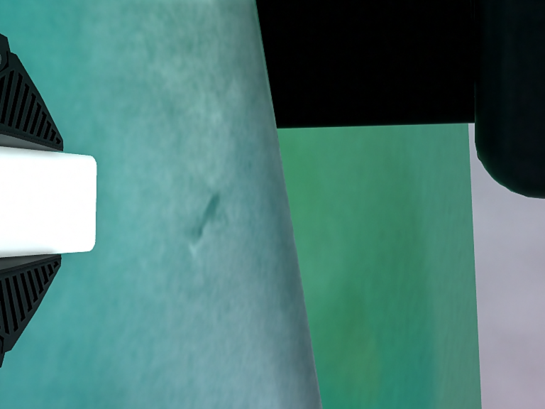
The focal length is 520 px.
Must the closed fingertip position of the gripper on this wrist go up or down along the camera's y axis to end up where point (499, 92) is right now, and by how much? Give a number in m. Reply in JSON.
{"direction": "up", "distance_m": 0.060}

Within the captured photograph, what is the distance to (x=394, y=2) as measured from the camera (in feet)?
1.57

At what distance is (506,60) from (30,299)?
254 millimetres

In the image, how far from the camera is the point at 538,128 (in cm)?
27.8

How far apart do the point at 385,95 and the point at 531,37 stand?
25.0 cm

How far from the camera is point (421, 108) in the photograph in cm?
49.9

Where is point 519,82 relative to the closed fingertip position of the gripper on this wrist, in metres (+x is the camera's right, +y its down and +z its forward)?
(0.223, -0.064, 0.078)

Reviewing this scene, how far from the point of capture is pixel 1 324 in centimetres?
15.5

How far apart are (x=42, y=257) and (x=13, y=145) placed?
0.04m

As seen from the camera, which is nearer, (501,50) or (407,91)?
(501,50)

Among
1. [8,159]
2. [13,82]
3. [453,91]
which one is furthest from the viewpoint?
[453,91]

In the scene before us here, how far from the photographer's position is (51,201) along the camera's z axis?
19.5 centimetres

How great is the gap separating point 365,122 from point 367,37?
0.275 ft

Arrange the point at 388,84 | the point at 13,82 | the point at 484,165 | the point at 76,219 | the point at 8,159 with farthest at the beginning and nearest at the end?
the point at 388,84 > the point at 484,165 > the point at 76,219 > the point at 8,159 > the point at 13,82

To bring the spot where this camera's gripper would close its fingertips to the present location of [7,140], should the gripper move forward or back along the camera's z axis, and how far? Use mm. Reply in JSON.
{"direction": "back", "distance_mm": 28}

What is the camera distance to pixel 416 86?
1.620ft

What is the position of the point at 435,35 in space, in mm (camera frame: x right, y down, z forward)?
(145, -150, 467)

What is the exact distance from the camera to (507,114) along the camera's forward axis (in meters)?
0.29

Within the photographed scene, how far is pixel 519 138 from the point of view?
28.6 cm

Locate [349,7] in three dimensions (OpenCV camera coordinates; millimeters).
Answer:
(74, -189, 504)

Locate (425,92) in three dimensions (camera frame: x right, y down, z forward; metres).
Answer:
(0.143, -0.104, 0.491)

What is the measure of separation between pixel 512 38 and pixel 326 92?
28.9 centimetres

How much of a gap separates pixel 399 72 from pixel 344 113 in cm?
7.5

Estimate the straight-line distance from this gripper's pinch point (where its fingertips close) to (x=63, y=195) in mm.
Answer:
14

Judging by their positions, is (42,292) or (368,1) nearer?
(42,292)

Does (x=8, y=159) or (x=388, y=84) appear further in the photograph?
(x=388, y=84)

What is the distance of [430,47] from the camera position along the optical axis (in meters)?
0.47
